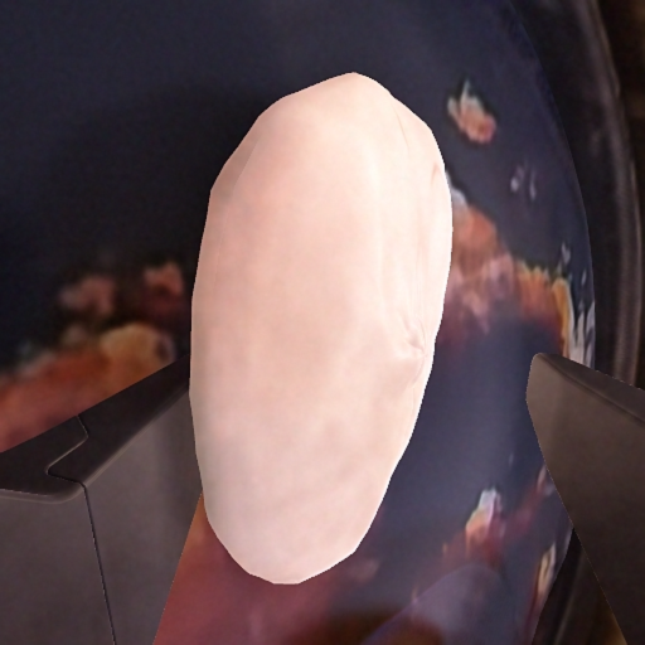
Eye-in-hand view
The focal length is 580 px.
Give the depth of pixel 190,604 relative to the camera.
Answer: Approximately 14.6cm.
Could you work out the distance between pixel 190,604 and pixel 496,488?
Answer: Approximately 13.2cm.
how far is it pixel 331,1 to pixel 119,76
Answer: Approximately 5.1cm.
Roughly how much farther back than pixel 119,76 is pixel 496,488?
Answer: Approximately 12.8cm.
